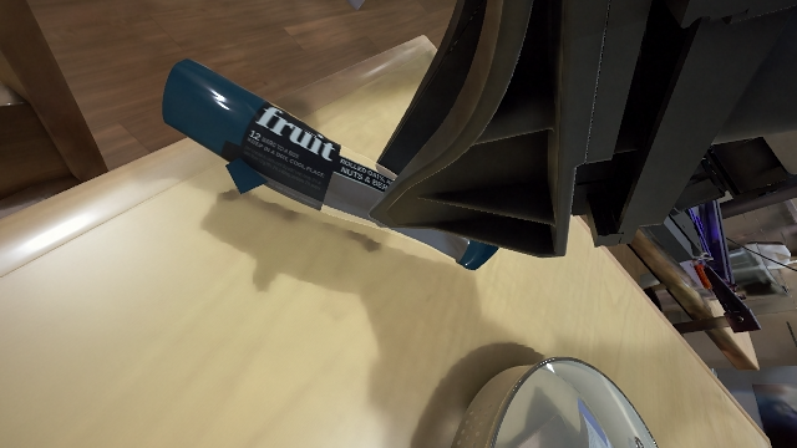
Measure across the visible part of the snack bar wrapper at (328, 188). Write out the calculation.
Real size ≈ 15.3 cm
Edges: (163, 94), (468, 269)
Size in the image = √((468 - 163)² + (269 - 94)²) = 352 px
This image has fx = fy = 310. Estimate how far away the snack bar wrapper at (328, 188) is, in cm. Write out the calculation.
Distance from the camera = focal length × real size / size in the image = 310 × 15.3 / 352 = 13.5 cm
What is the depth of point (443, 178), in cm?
10.9
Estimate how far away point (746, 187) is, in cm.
37.6
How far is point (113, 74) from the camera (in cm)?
89.0
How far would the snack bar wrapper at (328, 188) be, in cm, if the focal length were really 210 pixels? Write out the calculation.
Distance from the camera = focal length × real size / size in the image = 210 × 15.3 / 352 = 9.1 cm
